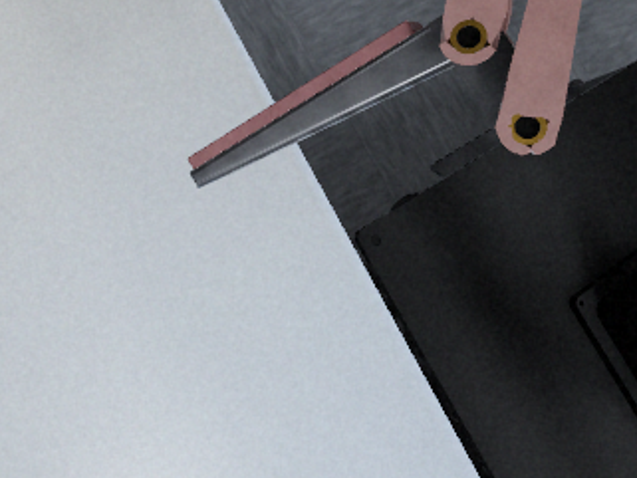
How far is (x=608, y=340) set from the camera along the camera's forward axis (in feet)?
2.92

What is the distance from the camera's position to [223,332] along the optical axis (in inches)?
13.03

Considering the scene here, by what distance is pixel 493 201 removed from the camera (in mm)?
864

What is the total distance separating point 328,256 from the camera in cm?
35.6

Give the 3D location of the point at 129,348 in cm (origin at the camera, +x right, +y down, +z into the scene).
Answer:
(-9.1, 5.1, 31.3)

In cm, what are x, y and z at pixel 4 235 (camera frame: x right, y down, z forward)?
(-14.9, -0.1, 29.2)

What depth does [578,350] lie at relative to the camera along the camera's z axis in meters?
0.89

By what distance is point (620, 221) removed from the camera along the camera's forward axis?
933 millimetres

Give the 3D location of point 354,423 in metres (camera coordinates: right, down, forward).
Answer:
(0.013, 0.087, 0.354)

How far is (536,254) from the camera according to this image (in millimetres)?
880

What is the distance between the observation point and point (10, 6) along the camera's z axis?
11.73 inches

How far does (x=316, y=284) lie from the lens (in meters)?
0.35
